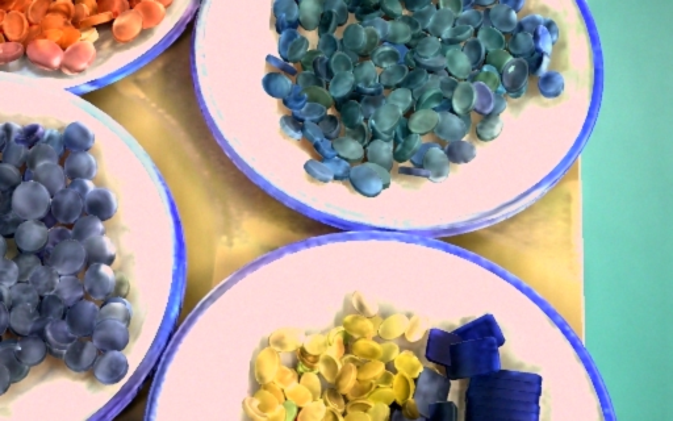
Operator: So how far away from us is the spot at (572, 333) in this picture?
Robot: 0.670 meters.
Operator: How far would I have to move to get from the spot at (576, 113) to the spot at (400, 387) in a straight line?
Robot: 0.177 meters.
Operator: Compute the depth of the spot at (400, 387) in camera coordinates.
Robot: 0.659 meters.
Operator: At what distance from the camera does the spot at (221, 415) appear?
Robot: 0.647 meters.
